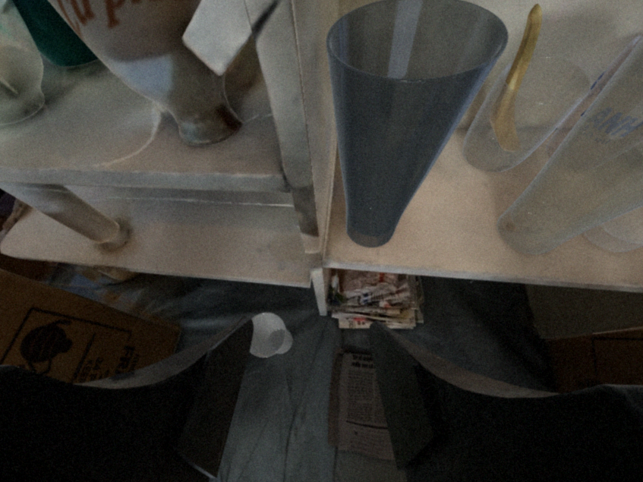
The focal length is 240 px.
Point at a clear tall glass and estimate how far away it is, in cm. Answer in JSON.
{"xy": [618, 174], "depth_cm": 14.3}
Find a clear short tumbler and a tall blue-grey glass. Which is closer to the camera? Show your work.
Clear short tumbler: at (553, 86), depth ≈ 24.1 cm
Tall blue-grey glass: at (428, 53), depth ≈ 14.8 cm
Depths: 14.8 < 24.1
Closer: tall blue-grey glass
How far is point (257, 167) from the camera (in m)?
0.145
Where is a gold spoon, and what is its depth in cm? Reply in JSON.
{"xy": [527, 38], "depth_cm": 18.9}
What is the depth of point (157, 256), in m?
0.367
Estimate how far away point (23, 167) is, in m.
0.165
